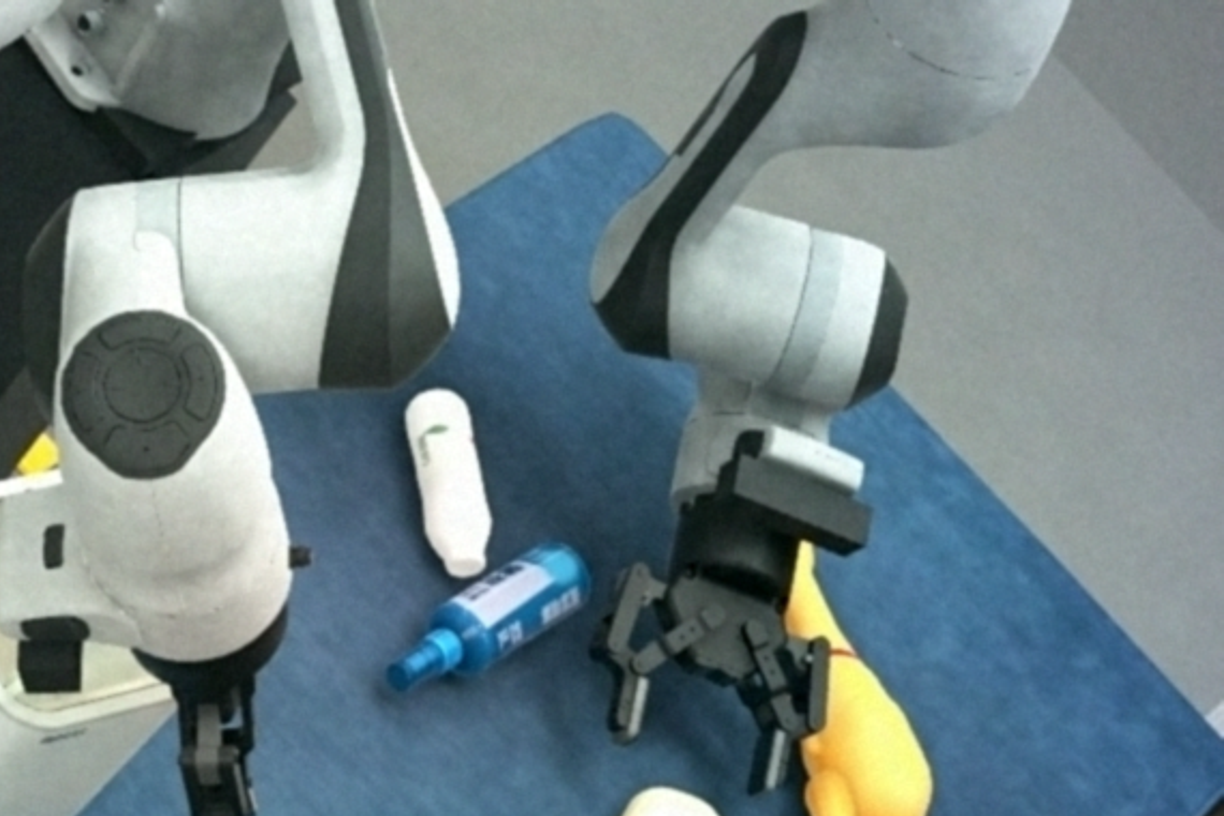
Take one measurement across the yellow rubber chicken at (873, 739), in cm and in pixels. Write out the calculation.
Real size ~ 6.5 cm
Opposite edges: (803, 747), (912, 735)
Apparent size = sqrt((912 - 803)**2 + (747 - 735)**2) = 110 px
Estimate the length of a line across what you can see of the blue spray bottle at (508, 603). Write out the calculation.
Real size ~ 4.3 cm
Opposite edges: (491, 575), (530, 637)
Apparent size = sqrt((530 - 491)**2 + (637 - 575)**2) = 73 px
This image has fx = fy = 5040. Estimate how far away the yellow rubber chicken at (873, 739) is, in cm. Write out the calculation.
Depth = focal length * real size / apparent size = 5040 * 6.5 / 110 = 297.8 cm
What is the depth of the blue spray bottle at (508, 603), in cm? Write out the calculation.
Depth = focal length * real size / apparent size = 5040 * 4.3 / 73 = 296.9 cm
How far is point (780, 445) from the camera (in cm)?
290.1
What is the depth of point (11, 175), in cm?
310.8
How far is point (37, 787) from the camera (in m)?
2.612
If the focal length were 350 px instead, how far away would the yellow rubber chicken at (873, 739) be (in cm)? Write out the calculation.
Depth = focal length * real size / apparent size = 350 * 6.5 / 110 = 20.7 cm
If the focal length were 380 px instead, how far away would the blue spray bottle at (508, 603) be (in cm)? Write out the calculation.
Depth = focal length * real size / apparent size = 380 * 4.3 / 73 = 22.4 cm
